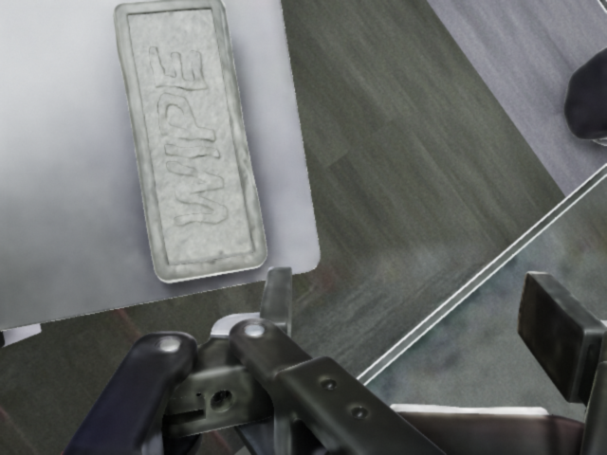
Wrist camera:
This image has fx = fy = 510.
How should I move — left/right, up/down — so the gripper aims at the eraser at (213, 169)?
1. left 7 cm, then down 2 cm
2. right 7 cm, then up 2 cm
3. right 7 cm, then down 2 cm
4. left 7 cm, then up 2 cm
4. left 7 cm, then up 2 cm

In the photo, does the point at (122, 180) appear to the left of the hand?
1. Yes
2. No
1. Yes

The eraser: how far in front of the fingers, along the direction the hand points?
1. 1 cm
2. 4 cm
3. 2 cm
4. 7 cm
4. 7 cm

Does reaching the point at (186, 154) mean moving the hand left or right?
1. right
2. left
2. left

